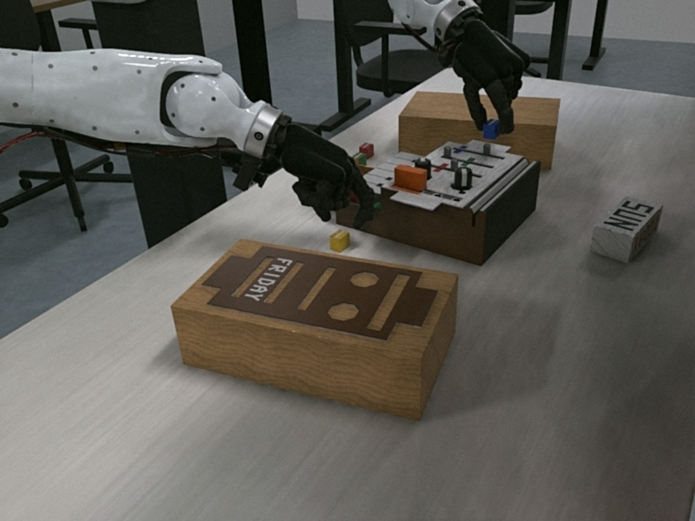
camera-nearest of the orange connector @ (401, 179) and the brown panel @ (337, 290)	the brown panel
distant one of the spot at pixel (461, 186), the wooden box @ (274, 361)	the spot at pixel (461, 186)
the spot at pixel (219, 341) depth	67.7 centimetres
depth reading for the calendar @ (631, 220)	87.5 centimetres
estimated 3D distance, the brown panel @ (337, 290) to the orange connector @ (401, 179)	26.1 centimetres
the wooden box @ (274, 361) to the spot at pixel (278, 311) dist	5.2 centimetres
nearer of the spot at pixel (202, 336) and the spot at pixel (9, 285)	the spot at pixel (202, 336)
